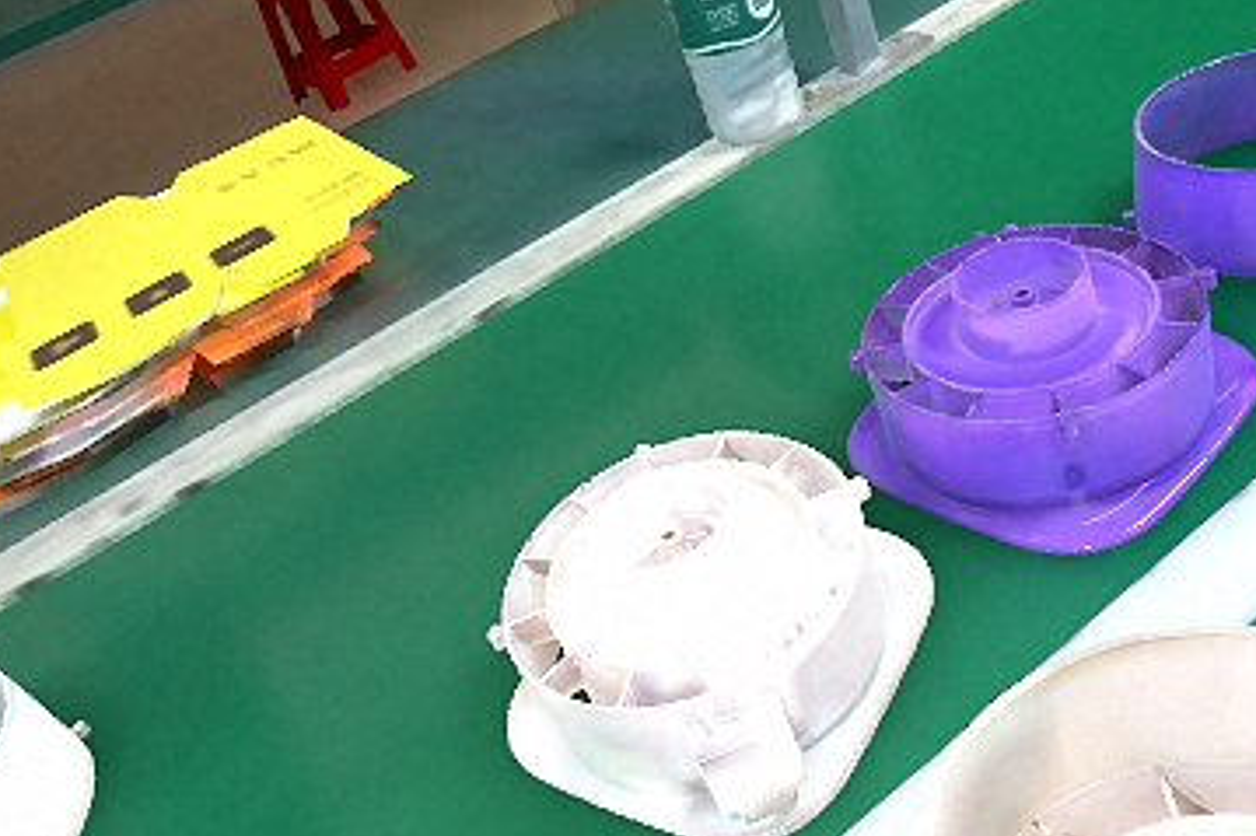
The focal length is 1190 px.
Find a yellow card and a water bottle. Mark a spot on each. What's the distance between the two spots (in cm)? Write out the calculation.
Yellow card: pixel (176, 271), depth ≈ 72.9 cm
Water bottle: pixel (739, 1), depth ≈ 70.5 cm
Difference in the image plane ≈ 38.0 cm
Depth difference = 72.9 − 70.5 = 2.4 cm
Distance = √(difference in the image plane² + depth difference²) = √(38.0² + 2.4²) = 38.1 cm
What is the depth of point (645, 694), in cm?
36.9
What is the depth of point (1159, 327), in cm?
42.0
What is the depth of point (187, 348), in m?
0.69
